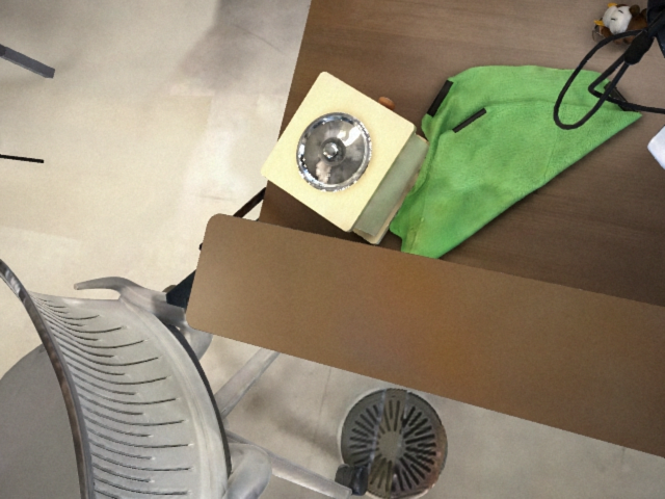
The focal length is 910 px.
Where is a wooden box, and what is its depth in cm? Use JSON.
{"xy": [393, 178], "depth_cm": 112.4}
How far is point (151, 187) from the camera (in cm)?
219.2
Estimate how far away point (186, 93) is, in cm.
219.5
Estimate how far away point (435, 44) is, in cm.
119.8
